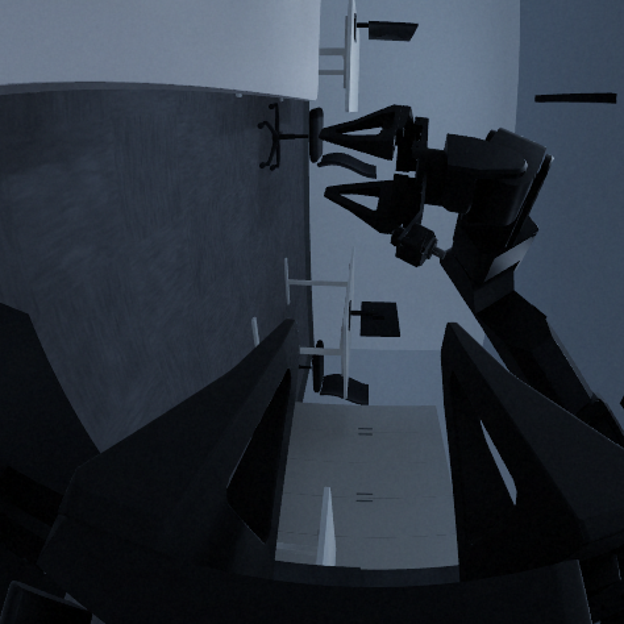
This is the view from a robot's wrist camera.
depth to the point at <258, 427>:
9.8 centimetres.
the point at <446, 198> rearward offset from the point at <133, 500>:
26.7 centimetres.
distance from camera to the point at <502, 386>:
6.7 centimetres.
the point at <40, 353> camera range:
64.3 centimetres.
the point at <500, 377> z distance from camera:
7.0 centimetres.
